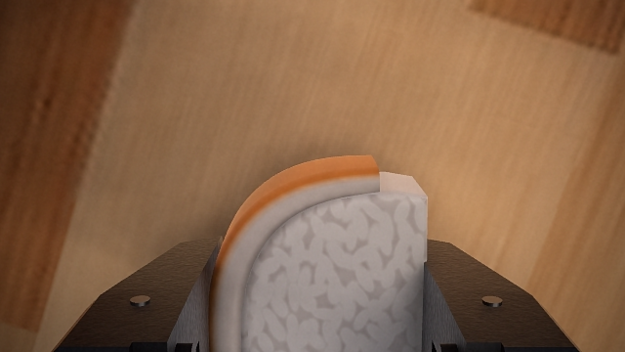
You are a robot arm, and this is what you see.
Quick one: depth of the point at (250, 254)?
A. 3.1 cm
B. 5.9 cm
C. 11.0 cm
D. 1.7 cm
C.
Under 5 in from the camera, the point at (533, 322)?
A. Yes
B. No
A.
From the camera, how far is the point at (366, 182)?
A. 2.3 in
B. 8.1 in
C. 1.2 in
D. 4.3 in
D.
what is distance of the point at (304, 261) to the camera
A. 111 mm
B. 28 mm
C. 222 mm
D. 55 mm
A.
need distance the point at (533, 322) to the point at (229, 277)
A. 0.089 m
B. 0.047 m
B.
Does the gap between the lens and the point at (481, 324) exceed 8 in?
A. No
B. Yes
A.
